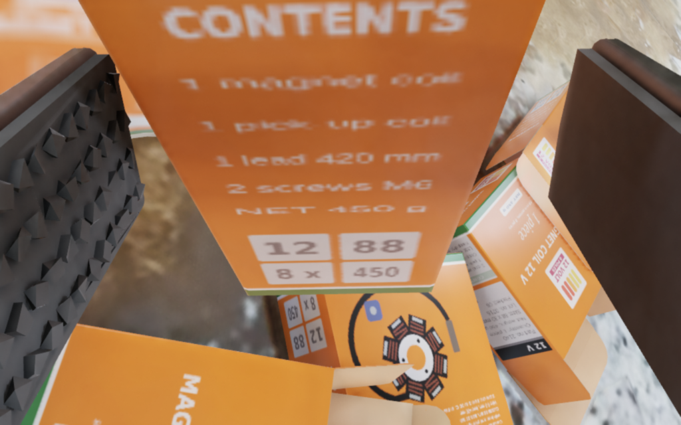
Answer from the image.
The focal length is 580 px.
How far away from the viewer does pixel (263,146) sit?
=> About 81 mm
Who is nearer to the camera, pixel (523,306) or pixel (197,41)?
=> Pixel (197,41)
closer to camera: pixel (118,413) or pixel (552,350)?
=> Pixel (118,413)
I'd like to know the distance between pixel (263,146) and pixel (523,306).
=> About 312 mm
